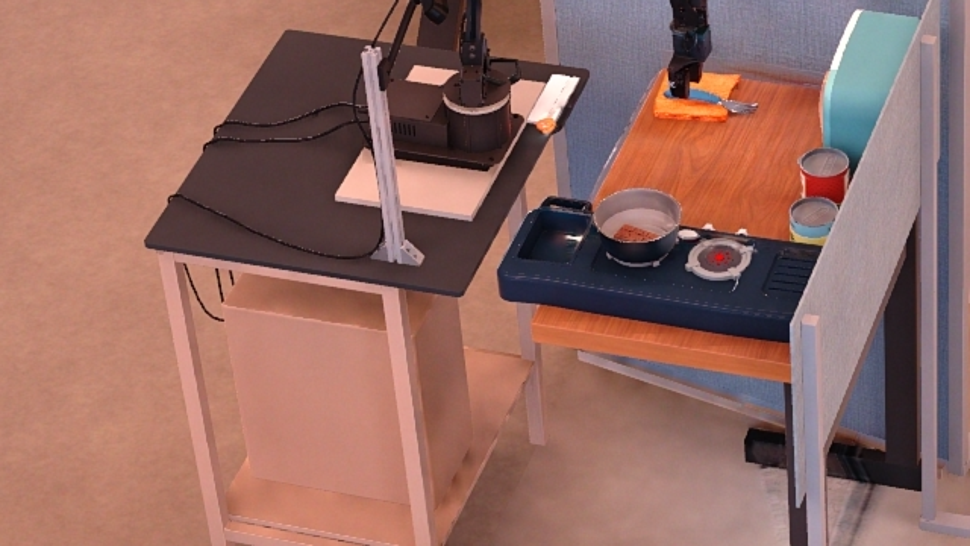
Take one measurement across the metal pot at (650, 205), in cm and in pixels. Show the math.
Real size ≈ 11.0 cm
Edges: (596, 225), (678, 225)
Apparent size = 678 - 596 = 82 px
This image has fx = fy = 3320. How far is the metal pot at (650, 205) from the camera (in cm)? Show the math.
Distance = focal length × real size / apparent size = 3320 × 11.0 / 82 = 445.4 cm
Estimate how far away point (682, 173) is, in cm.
460.2
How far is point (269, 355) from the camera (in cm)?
481.8
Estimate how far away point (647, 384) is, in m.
5.36
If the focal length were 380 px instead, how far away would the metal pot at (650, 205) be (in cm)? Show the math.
Distance = focal length × real size / apparent size = 380 × 11.0 / 82 = 51.0 cm
